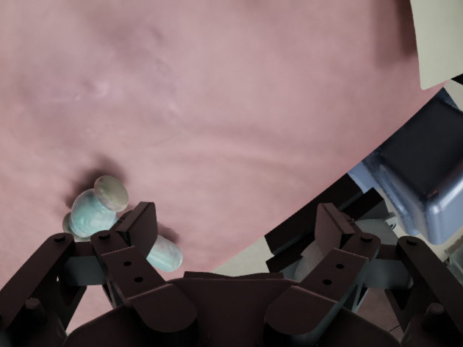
How should I move — left/right, up/down — so the gripper aims at the surface at column 458, row 19, in mm?
Answer: right by 207 millimeters, up by 149 millimeters
Tell me whether the surface at column 176, row 264 is left or right of the end effector.
Answer: left
Determine, in the wrist camera frame, whether the TCP must shift up or down to point straight at the surface at column 176, row 264.
Answer: down
Lateral shift needed to align the end effector with the surface at column 342, row 207, in mm?
Answer: right by 130 millimeters
Forward distance along the gripper's pointing direction, fingertips to the surface at column 176, row 264, in mm?
Answer: 96 millimeters
How far does the TCP still need to travel forward to reach the level of the surface at column 342, row 207, in mm?
Answer: 170 millimeters
